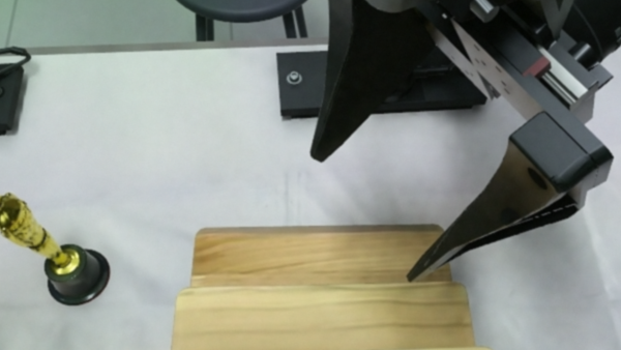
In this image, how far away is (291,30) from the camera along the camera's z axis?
1.16m

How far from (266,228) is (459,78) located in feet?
0.88

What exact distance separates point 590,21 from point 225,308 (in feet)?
0.92

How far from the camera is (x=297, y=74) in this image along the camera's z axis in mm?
569

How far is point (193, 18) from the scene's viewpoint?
166.7 cm

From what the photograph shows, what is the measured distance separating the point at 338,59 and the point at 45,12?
1675mm

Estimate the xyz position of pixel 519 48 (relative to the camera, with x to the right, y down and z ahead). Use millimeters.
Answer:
(59, -36, 157)

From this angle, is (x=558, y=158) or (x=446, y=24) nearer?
(x=558, y=158)

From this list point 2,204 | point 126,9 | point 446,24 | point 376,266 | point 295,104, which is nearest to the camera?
point 446,24

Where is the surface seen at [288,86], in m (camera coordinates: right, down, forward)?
(-0.022, -0.088, 0.569)

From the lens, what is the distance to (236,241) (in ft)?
1.45

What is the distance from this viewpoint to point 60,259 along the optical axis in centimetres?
44.8

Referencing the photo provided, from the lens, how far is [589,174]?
14.8 cm

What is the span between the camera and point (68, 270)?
45.6 centimetres

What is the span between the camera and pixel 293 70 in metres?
0.58

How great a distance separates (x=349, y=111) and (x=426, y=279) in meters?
0.21

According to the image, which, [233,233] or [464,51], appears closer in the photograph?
[464,51]
